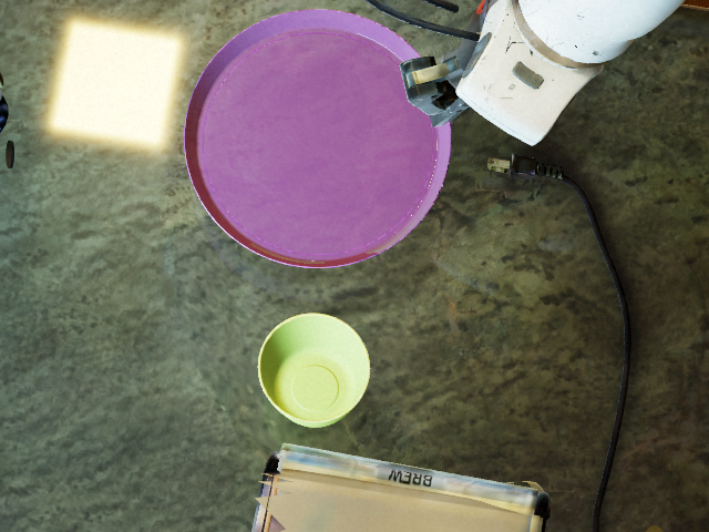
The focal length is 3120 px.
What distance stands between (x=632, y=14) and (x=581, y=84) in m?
0.09

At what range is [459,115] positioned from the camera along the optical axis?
85.26 inches

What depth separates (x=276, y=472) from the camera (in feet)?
6.02

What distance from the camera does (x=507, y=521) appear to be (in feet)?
6.01

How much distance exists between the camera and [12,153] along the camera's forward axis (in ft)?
6.58

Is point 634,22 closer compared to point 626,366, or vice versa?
point 634,22

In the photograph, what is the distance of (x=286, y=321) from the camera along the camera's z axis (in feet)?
6.95

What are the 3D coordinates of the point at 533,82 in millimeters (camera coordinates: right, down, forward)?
(113, -116, 1973)

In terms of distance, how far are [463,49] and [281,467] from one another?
1.176 feet

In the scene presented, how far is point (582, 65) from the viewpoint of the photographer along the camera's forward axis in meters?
1.98

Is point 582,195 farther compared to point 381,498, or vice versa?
point 582,195

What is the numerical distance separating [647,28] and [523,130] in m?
0.11

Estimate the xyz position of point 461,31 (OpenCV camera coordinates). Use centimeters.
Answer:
(6.9, -15.1, 200.9)

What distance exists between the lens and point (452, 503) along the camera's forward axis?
6.022 feet

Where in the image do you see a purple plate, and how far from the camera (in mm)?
(322, 139), 2189 mm

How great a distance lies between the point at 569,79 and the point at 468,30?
10.2 centimetres

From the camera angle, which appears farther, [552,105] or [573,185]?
[573,185]

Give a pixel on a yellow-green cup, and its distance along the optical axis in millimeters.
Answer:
(331,356), 2198 millimeters

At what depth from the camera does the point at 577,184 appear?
2222 mm
